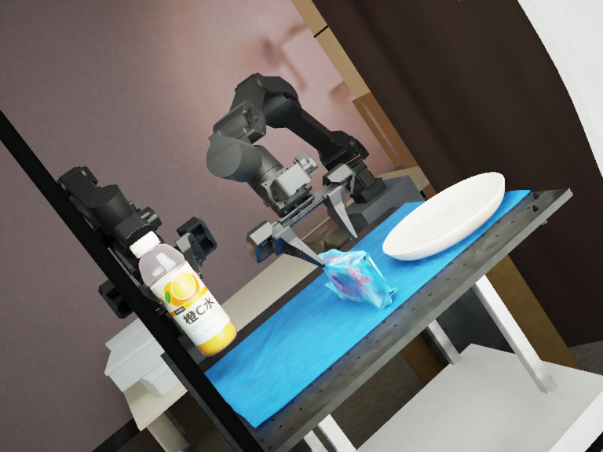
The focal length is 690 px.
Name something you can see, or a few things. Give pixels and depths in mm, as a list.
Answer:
- blue packet (370, 285): 894 mm
- orange drink bottle (173, 294): 974 mm
- plate (418, 235): 1057 mm

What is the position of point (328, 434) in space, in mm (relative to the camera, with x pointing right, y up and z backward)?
(36, -274, -908)

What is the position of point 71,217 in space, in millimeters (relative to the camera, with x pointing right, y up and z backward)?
(-180, 6, -538)

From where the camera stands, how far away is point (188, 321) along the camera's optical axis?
0.984 meters

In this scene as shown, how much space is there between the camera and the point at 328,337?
0.924 meters

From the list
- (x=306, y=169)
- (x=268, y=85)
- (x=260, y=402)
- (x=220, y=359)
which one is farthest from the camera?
(x=268, y=85)

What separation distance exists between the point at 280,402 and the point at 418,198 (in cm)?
77.7

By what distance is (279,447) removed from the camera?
0.734 m

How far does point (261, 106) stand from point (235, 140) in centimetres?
21.6

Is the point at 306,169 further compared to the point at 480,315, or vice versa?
the point at 480,315

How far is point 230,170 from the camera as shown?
0.935 m

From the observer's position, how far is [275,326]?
1.116m

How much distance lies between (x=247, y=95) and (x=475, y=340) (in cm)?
79.4

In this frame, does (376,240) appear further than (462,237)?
Yes

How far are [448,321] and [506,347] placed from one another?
0.162m

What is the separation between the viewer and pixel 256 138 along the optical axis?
3.398 feet

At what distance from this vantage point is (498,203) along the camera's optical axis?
3.053ft

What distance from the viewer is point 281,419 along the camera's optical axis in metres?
0.793
